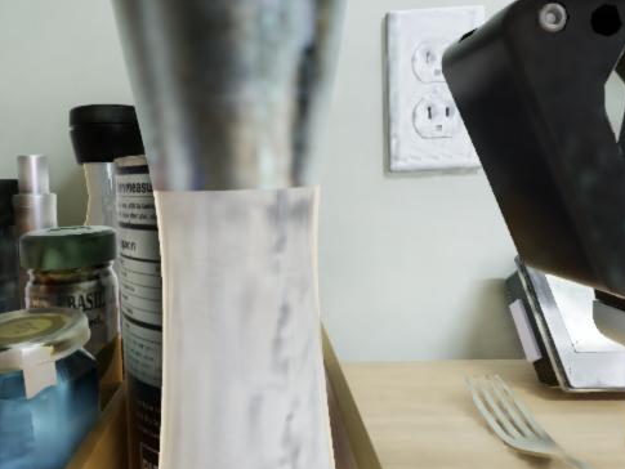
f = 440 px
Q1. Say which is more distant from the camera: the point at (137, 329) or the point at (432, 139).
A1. The point at (432, 139)

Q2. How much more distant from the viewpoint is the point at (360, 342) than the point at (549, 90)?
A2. 265 millimetres

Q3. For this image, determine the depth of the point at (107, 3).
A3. 290 millimetres

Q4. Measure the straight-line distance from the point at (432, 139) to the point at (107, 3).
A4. 257 millimetres

